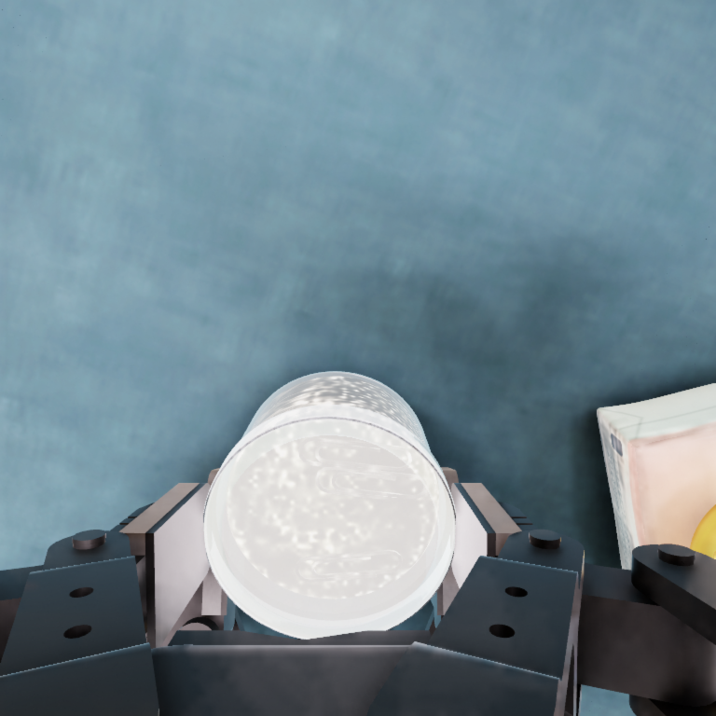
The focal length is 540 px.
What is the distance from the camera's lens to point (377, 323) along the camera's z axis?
0.159 metres

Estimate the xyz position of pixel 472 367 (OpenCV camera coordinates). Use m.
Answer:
(0.035, 0.003, 0.163)

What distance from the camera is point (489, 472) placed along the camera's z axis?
0.561ft

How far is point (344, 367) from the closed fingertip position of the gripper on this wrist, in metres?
0.049

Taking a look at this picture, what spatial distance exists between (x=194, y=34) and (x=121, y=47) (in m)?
0.020

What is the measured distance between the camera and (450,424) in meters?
0.167

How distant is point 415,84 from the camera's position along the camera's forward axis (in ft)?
0.471

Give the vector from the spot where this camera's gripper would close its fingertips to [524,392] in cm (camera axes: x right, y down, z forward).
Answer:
(5.8, -3.0, 3.3)

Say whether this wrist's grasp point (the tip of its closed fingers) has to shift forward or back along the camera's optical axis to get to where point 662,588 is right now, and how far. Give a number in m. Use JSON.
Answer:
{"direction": "back", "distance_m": 0.055}

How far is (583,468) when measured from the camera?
6.73 inches

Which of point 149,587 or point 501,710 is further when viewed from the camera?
point 149,587

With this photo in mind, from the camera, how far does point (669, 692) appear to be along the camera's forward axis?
0.256 feet

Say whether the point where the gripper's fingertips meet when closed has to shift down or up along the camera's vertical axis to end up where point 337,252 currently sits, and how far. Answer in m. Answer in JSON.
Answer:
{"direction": "up", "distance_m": 0.071}

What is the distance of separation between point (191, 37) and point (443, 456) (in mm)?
138

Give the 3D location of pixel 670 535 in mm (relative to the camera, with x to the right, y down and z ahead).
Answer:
(86, 49, 148)

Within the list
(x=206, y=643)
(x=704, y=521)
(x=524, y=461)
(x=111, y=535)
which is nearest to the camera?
(x=206, y=643)

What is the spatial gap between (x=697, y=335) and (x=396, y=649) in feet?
0.475

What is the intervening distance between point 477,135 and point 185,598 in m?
0.135

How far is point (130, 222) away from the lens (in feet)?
0.499

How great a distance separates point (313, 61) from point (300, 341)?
76mm

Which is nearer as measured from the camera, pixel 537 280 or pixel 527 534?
pixel 527 534

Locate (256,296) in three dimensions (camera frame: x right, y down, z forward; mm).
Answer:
(-30, -18, 157)

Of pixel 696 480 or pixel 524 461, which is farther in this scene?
pixel 524 461

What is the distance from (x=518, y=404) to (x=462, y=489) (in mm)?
52

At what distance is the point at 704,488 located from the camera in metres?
0.144

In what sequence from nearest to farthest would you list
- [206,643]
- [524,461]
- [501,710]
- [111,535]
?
1. [501,710]
2. [206,643]
3. [111,535]
4. [524,461]

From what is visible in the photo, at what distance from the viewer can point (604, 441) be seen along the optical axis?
0.534 feet
